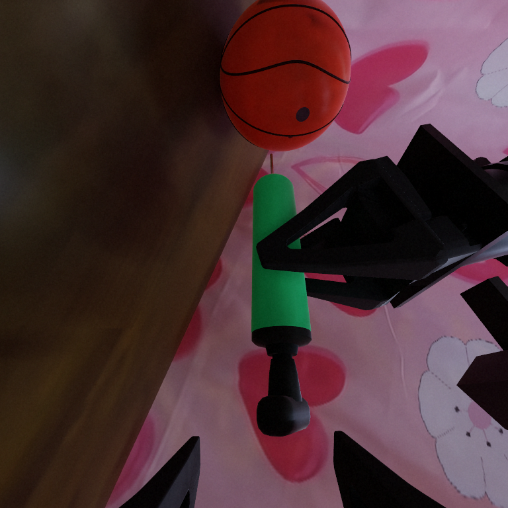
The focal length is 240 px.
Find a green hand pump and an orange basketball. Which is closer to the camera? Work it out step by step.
Green hand pump: pixel (284, 335), depth ≈ 10.5 cm
Orange basketball: pixel (279, 112), depth ≈ 20.8 cm
Depths: 10.5 < 20.8
Closer: green hand pump
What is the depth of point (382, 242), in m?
0.118
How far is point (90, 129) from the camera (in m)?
0.134
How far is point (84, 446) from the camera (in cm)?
20.7
